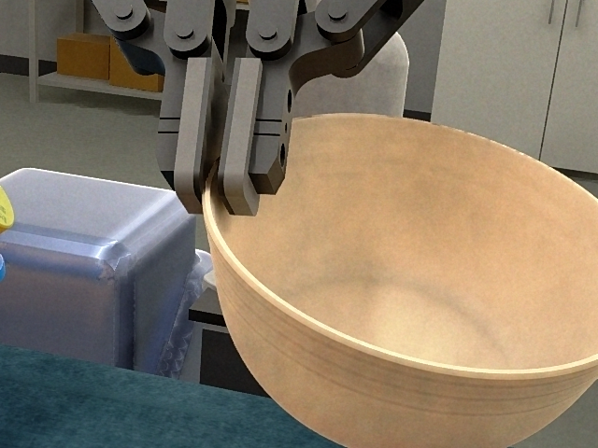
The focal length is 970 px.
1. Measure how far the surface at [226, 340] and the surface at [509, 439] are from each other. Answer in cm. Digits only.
52.7
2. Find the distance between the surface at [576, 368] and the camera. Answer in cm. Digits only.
21.2
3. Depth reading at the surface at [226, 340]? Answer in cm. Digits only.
74.6
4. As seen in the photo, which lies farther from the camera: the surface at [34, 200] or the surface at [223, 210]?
surface at [34, 200]
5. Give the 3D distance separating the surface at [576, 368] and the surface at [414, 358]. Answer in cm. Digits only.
3.8
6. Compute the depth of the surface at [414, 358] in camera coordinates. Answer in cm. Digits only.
20.4
